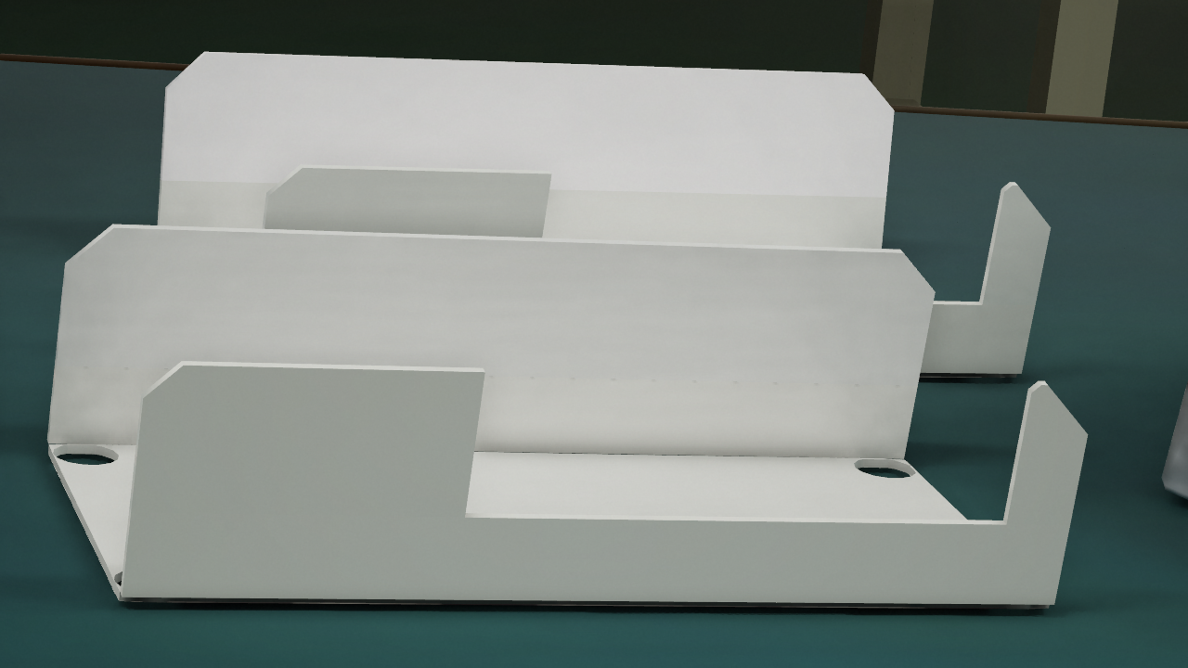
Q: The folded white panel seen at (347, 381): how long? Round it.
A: 0.11 m
